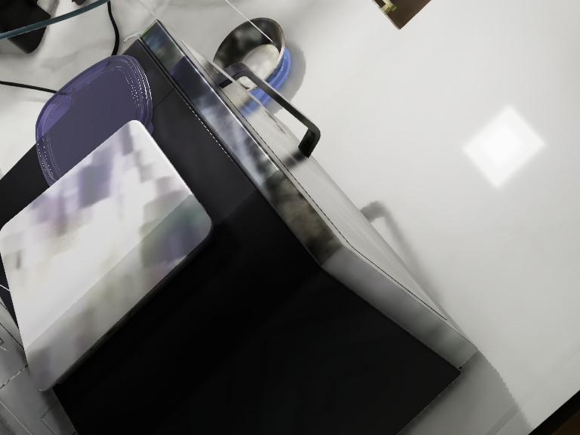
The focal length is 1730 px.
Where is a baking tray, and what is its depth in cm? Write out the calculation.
Position in the image: (124, 198)
Edge pixels: (16, 317), (183, 179)
Span in the image = √((183 - 16)² + (317 - 179)²) = 217 px
True span ≈ 26.9 cm
Depth = focal length · true span / span in the image = 1730 · 26.9 / 217 = 214.5 cm
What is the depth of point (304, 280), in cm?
188.0
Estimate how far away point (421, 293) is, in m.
2.065
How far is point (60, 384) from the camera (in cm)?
203.9
